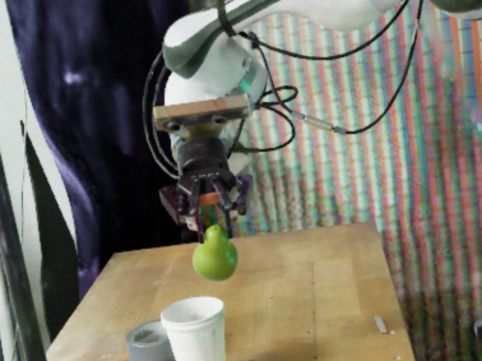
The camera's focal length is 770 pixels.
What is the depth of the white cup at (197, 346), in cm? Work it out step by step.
Actual size ≈ 7.2 cm
Opposite edges: (172, 346), (224, 346)
Apparent size = 224 - 172 = 52 px
Distance = focal length · actual size / apparent size = 770 · 7.2 / 52 = 106.6 cm
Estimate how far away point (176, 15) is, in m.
1.852
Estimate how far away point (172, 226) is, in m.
1.936
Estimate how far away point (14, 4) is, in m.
1.814
